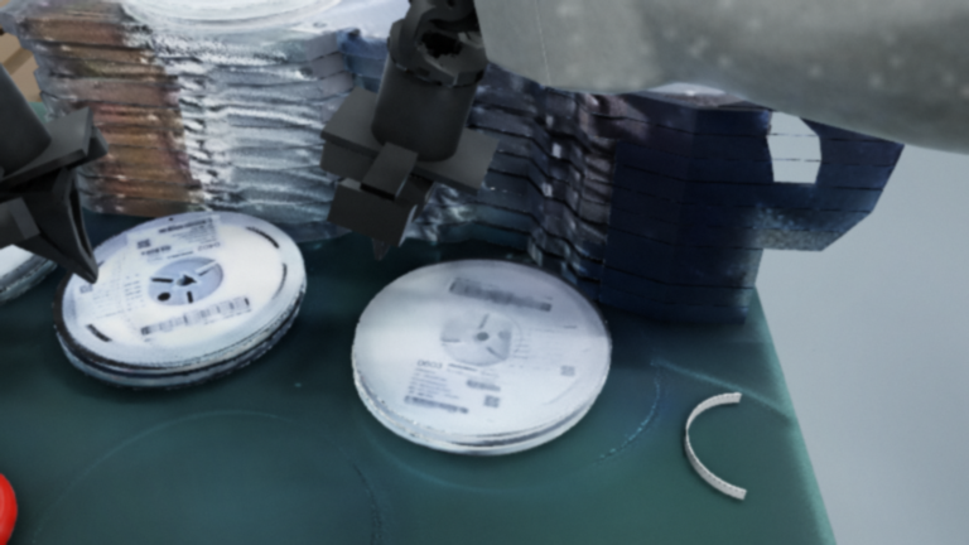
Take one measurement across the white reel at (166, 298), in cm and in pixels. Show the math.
Real size ≈ 17.6 cm
Endpoints: (55, 326), (304, 264)
Size in the image = √((304 − 55)² + (326 − 264)²) = 257 px
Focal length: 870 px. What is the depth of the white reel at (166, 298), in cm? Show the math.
Depth = focal length × real size / size in the image = 870 × 17.6 / 257 = 59.6 cm
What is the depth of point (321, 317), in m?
0.649
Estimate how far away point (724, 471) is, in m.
0.541
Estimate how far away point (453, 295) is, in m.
0.633
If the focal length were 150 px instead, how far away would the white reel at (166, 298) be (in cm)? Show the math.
Depth = focal length × real size / size in the image = 150 × 17.6 / 257 = 10.3 cm
